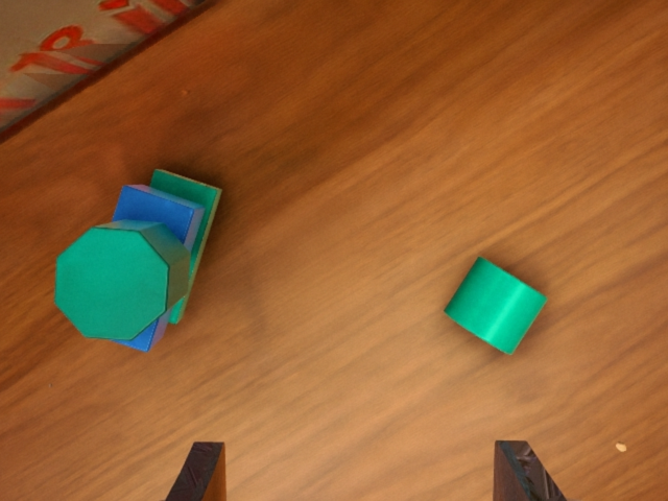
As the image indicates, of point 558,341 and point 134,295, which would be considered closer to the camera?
point 134,295

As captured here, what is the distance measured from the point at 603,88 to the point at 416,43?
0.276 feet

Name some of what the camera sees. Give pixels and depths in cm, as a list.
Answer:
- blue block (138, 198): 28.1 cm
- green half round block (497, 312): 31.4 cm

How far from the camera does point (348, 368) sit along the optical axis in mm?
335

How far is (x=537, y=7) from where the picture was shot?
31.9 centimetres

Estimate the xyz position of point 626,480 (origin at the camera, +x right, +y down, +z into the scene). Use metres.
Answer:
(0.135, 0.106, 0.342)

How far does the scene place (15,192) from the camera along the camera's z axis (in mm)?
325

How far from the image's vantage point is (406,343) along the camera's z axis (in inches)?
13.15

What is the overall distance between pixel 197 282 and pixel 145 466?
8.9 centimetres

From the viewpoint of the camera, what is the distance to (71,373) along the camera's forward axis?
1.095ft

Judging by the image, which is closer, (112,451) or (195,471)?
(195,471)

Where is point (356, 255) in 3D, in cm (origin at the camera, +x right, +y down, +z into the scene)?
(1.0, 0.2, 32.9)

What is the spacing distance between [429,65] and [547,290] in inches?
4.45

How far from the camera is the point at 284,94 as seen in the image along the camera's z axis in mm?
321

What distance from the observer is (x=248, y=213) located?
0.327 m

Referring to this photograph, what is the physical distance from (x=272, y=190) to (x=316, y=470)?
0.426 ft

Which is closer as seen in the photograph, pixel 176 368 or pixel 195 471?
pixel 195 471

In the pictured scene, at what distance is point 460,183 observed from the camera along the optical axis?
326 millimetres
